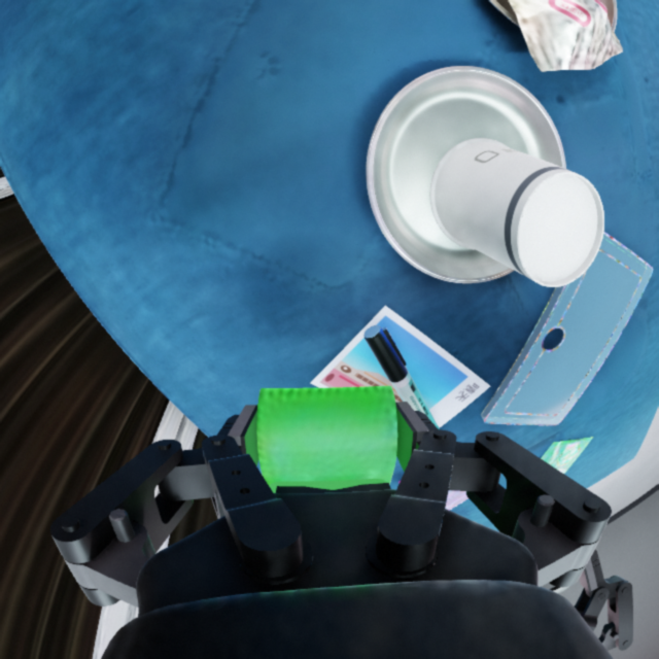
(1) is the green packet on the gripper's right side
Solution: Yes.
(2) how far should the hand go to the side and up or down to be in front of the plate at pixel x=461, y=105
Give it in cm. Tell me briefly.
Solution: Move 8.1 centimetres right and 17.7 centimetres up to align with the plate at pixel x=461, y=105.
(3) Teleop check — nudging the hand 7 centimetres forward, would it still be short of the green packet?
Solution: Yes.
